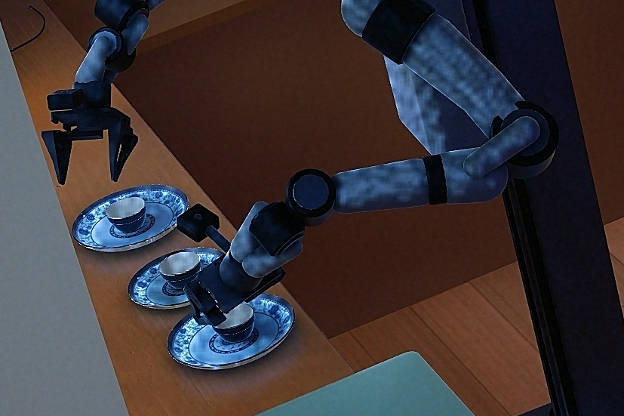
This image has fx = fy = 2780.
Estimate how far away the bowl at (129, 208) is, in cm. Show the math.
True size ≈ 5.7 cm
Opposite edges: (108, 220), (146, 210)
Size in the image = sqrt((146 - 108)^2 + (220 - 210)^2) = 39 px
Depth = focal length * true size / size in the image = 2780 * 5.7 / 39 = 406.3 cm
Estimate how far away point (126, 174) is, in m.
4.26
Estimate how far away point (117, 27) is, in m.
4.05
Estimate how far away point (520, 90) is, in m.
3.89
